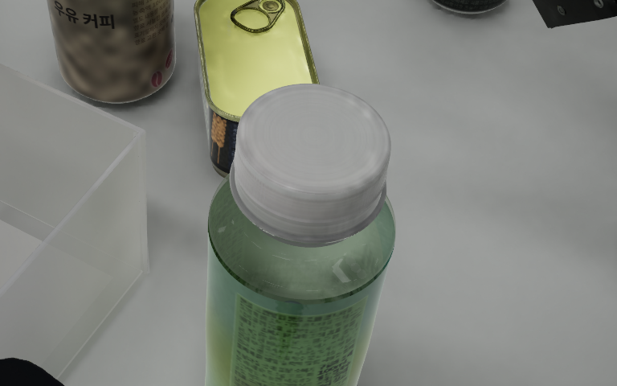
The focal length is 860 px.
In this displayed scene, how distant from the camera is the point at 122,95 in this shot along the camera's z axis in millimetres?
459

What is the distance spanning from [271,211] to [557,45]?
382 millimetres

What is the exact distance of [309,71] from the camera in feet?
1.420

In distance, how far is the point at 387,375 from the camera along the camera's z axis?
379 millimetres

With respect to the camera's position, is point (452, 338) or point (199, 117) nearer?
point (452, 338)

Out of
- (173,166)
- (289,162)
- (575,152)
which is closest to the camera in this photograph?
(289,162)

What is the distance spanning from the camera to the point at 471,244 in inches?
16.99

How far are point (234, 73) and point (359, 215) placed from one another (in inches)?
8.86

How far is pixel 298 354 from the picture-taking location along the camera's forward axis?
248mm

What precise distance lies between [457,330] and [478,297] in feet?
0.073

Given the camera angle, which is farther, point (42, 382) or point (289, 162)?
point (289, 162)

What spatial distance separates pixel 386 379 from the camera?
37.8 centimetres

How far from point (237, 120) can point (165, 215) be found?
0.063 m

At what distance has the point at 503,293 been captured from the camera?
0.414 m

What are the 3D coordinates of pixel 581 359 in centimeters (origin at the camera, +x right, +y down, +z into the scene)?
(12.6, 7.7, 39.4)

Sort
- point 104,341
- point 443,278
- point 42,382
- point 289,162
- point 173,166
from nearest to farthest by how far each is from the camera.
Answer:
point 42,382, point 289,162, point 104,341, point 443,278, point 173,166

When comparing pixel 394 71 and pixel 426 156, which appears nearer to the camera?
pixel 426 156

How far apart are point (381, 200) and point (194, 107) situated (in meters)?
0.267

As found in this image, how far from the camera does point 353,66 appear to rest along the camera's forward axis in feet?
1.676

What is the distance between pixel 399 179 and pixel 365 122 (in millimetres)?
236

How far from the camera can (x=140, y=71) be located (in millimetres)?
451

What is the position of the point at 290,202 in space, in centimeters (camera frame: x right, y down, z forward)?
(-0.4, 0.2, 20.8)

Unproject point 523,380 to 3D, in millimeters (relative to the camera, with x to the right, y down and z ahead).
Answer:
(96, 84, 384)
